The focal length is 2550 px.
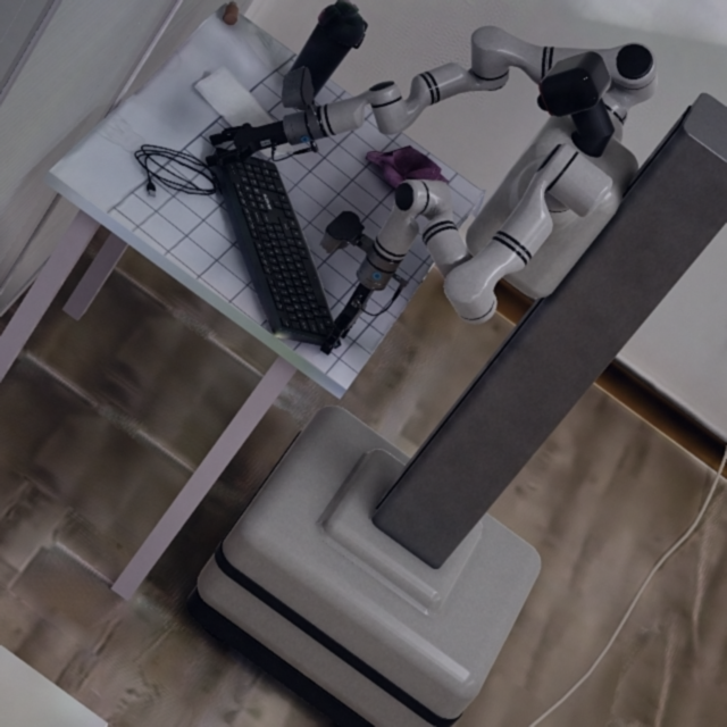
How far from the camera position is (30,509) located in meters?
4.87

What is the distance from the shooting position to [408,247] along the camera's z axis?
167.30 inches

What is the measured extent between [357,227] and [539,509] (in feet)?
5.21

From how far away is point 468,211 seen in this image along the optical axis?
16.173ft

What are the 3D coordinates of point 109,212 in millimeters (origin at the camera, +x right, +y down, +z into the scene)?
(-431, -255, 4332)

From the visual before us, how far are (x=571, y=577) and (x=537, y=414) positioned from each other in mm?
1126

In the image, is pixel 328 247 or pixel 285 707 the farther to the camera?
pixel 285 707

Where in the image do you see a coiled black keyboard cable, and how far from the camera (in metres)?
[152, 186], 4.432 metres

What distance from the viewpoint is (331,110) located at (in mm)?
4501

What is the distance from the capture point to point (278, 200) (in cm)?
458.9

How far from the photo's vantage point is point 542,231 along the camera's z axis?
411.2 cm

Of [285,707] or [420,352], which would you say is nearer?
[285,707]

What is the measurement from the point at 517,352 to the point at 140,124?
78.7 cm

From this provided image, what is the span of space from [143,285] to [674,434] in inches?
56.54

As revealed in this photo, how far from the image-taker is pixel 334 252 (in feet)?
15.09

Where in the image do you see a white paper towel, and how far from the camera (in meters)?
(240, 107), 4.740 meters

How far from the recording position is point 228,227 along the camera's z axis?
4482 mm

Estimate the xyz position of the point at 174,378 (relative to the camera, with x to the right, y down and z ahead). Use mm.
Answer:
(-397, 32, 5361)

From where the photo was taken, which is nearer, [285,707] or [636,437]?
[285,707]
